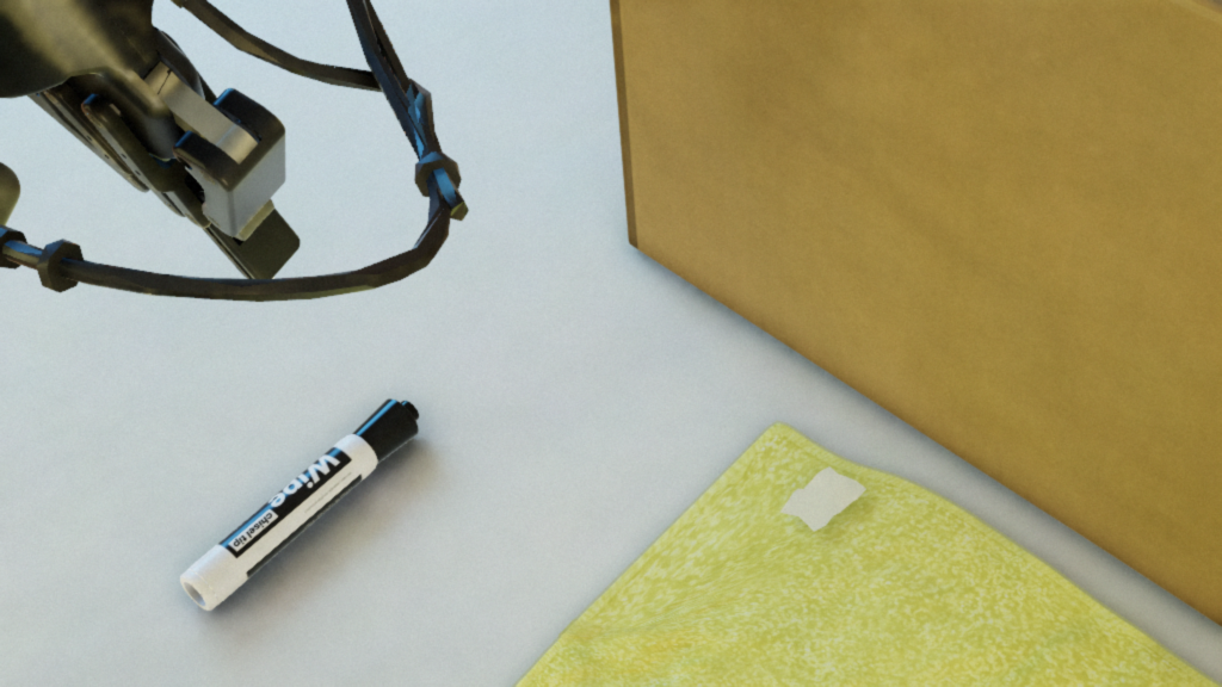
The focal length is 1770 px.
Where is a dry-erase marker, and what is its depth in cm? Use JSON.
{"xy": [292, 501], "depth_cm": 70.9}
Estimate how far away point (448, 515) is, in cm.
72.5
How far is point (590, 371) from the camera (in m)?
0.775
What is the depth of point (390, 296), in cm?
81.1
